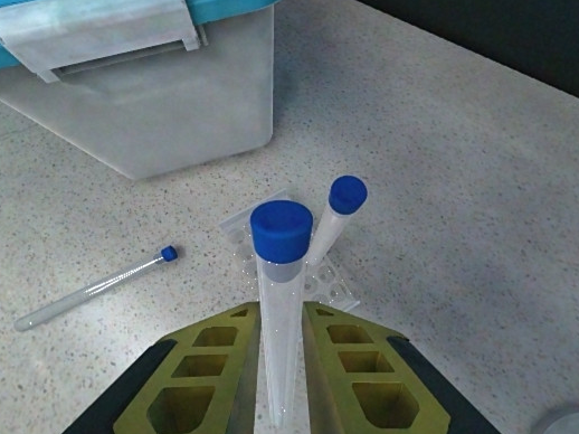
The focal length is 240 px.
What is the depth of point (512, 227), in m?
0.266
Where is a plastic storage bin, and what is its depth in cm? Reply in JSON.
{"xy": [111, 41], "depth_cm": 13.0}
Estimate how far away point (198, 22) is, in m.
0.137
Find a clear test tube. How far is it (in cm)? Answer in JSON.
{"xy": [277, 349], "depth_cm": 8.6}
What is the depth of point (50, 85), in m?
0.158
